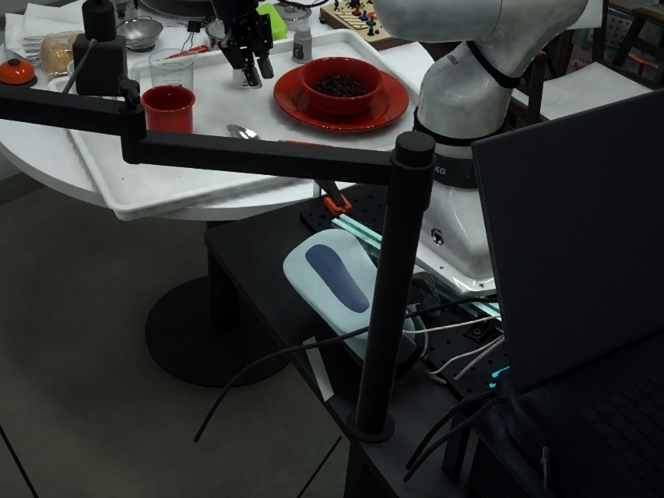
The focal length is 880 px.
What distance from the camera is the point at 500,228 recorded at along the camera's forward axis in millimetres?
809

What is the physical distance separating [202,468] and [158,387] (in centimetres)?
25.6

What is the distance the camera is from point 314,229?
4.097 feet

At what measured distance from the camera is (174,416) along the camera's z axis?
1.998m

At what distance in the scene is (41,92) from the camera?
0.773 m

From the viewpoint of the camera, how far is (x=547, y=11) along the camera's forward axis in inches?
38.46

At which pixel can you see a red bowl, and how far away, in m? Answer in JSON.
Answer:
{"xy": [356, 104], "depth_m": 1.614}

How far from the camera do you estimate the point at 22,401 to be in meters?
2.005

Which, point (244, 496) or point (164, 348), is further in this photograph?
point (164, 348)

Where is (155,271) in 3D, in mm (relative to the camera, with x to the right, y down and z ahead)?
(-478, 62, 2375)

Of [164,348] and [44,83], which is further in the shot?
[164,348]

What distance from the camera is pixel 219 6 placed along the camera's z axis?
1429 millimetres

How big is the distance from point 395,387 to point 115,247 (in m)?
1.571

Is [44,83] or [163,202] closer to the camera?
[163,202]

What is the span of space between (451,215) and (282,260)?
253 mm

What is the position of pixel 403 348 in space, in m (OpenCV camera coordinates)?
(0.080, 0.111, 0.975)

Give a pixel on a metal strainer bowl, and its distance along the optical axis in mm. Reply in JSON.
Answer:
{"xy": [152, 30], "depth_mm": 1839}

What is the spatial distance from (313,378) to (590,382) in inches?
13.06

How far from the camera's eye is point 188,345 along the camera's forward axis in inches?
84.33
